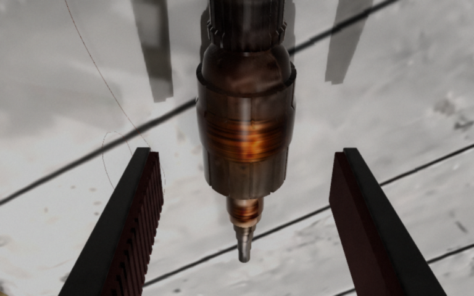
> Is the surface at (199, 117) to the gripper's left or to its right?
left
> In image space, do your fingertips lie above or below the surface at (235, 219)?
above
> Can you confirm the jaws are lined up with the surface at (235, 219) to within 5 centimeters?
yes
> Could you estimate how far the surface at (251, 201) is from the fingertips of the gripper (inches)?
1.0 inches
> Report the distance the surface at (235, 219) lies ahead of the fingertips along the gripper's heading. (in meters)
0.015 meters
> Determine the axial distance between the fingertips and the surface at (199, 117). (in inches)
0.2 inches
